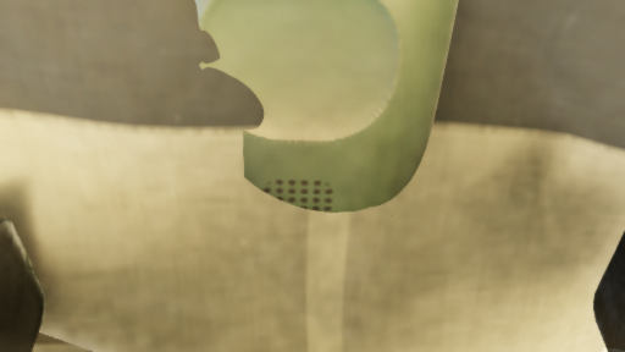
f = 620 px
In camera coordinates, point column 87, row 220 has a depth of 9.9 centimeters.
Out of point column 140, row 105 and point column 320, row 251, the one further from the camera is point column 320, row 251.
Between point column 344, row 328 and point column 64, row 109, the one lying at greater depth is point column 344, row 328.
The straight-line distance between point column 320, row 251 and point column 140, row 105 is 4.2 centimeters.
